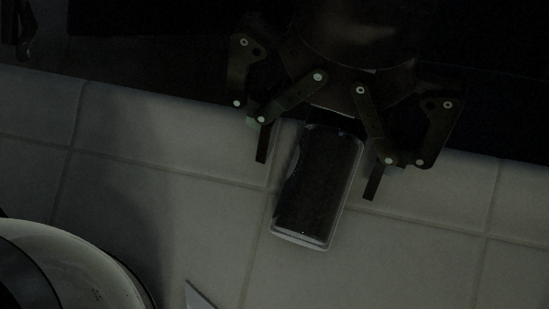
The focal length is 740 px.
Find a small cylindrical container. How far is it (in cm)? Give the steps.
Position in the image: (306, 215)
Edges: (296, 243), (336, 129)
Size in the image = sqrt((336 - 296)^2 + (243 - 129)^2) = 121 px
Actual size ≈ 8.1 cm
Distance from the camera = focal length * actual size / size in the image = 740 * 8.1 / 121 = 49.5 cm
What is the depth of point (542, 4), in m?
1.03
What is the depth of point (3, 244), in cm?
35.6
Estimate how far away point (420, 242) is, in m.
0.51
